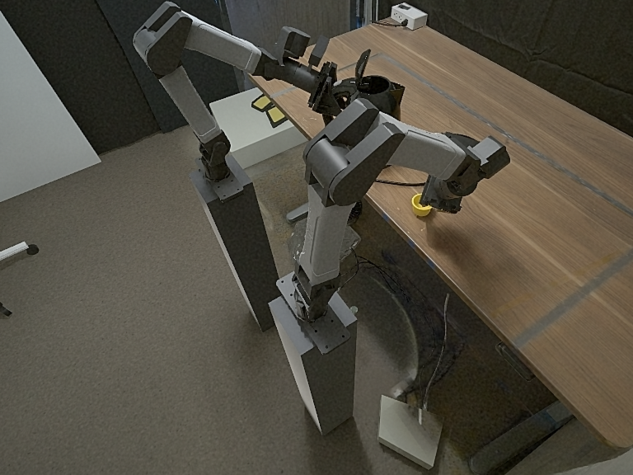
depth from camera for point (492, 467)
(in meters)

1.34

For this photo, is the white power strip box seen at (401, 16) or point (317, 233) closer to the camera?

point (317, 233)

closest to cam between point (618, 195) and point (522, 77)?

point (618, 195)

